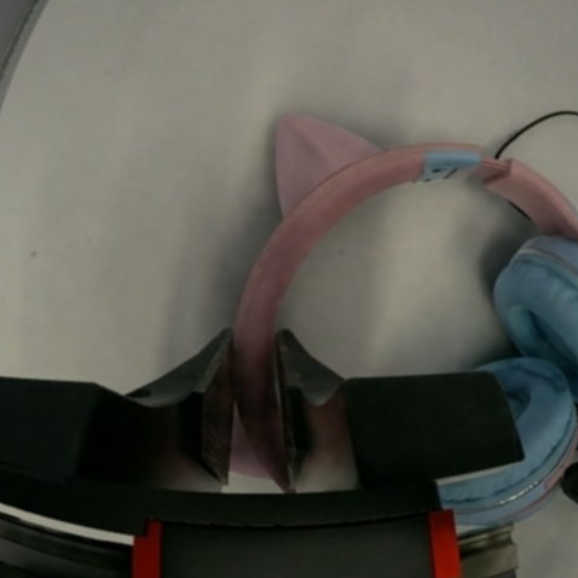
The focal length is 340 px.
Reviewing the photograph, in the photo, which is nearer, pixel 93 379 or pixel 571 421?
pixel 571 421

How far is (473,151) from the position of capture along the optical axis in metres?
0.105

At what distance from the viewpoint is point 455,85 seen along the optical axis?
0.147 metres

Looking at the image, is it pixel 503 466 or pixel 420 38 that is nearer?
pixel 503 466

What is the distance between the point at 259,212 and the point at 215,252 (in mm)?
29

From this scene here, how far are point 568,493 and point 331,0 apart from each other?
26.6 centimetres

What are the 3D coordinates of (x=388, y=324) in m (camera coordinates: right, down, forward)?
(0.050, 0.017, 0.165)

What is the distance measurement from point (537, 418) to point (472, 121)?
14.6 centimetres

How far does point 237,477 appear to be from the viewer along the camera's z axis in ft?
0.593

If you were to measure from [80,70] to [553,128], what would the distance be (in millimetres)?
281

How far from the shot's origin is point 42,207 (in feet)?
0.538

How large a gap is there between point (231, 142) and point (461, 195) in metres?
0.117

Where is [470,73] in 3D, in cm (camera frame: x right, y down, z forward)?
(9.9, -12.1, 14.5)

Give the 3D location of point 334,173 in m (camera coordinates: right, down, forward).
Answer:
(0.016, -0.041, 0.116)

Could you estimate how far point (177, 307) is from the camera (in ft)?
0.553

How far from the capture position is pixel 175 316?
169 millimetres

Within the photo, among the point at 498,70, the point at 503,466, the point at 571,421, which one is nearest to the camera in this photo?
the point at 503,466

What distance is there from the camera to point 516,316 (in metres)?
0.139

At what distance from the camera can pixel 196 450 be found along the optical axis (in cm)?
7.2

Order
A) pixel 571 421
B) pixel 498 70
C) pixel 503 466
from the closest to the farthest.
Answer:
pixel 503 466
pixel 571 421
pixel 498 70

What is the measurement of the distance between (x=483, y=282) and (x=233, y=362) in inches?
5.17

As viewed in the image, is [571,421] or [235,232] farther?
[235,232]

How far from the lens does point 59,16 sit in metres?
0.146
